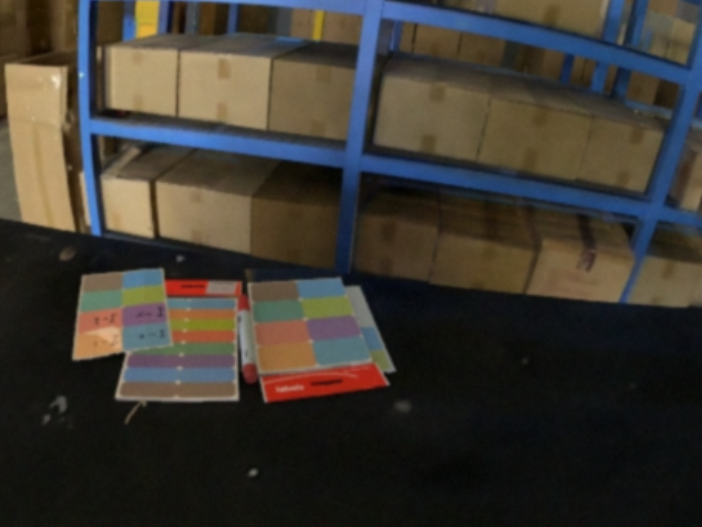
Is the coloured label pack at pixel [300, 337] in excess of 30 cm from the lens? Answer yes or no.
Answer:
yes
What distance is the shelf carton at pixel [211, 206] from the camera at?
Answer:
approx. 165.2 cm
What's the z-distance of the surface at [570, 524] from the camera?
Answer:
approx. 37.7 cm
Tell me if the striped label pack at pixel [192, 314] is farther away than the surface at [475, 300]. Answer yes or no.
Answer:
no
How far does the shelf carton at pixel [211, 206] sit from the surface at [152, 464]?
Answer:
approx. 133.2 cm
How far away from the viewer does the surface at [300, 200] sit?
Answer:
approx. 160.7 cm
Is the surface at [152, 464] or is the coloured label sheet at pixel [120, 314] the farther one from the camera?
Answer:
the coloured label sheet at pixel [120, 314]
